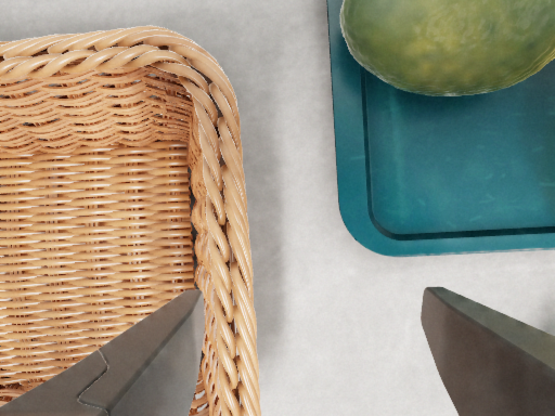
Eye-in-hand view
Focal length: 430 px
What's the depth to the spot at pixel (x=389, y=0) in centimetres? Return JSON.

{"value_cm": 15}

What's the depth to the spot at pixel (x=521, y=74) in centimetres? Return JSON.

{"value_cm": 16}

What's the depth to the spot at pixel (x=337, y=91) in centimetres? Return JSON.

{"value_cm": 20}

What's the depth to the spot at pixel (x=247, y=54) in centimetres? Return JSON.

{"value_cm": 22}

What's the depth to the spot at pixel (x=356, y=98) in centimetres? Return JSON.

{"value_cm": 20}

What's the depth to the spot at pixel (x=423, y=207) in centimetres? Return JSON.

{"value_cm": 21}

